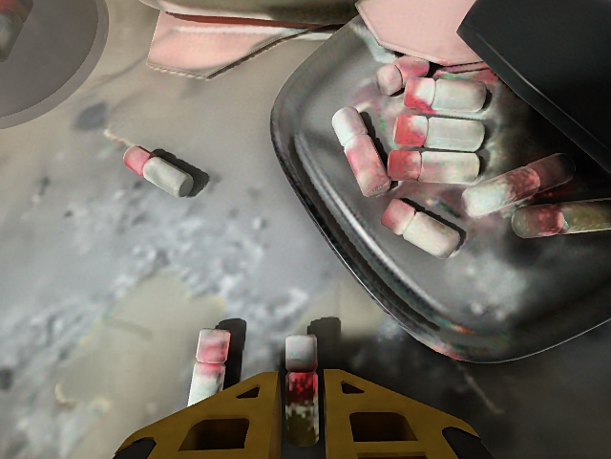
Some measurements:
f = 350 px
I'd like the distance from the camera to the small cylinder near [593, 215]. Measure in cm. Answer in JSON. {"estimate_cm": 8.6}
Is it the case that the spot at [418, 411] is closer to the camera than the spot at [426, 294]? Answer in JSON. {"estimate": true}
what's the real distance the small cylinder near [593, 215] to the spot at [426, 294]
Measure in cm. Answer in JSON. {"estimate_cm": 4.4}
